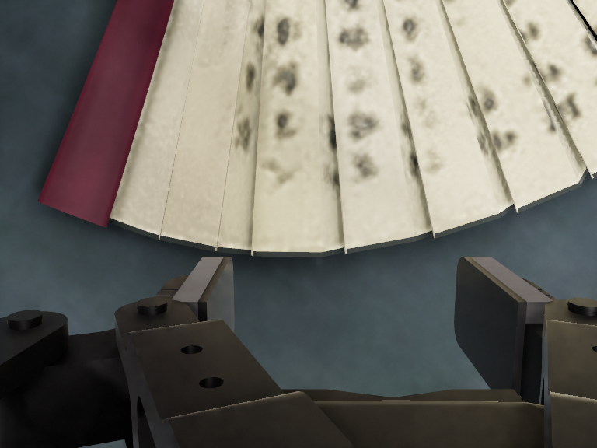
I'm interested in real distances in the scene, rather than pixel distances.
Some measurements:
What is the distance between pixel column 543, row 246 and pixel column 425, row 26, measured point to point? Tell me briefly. That's roughly 12.7 centimetres.
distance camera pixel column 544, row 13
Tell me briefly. Its depth is about 26.7 centimetres.
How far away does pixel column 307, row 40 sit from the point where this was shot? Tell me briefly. Depth: 24.8 centimetres.
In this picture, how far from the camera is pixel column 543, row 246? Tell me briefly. I'd estimate 29.2 centimetres.
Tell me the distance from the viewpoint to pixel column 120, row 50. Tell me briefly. It's 24.4 centimetres away.
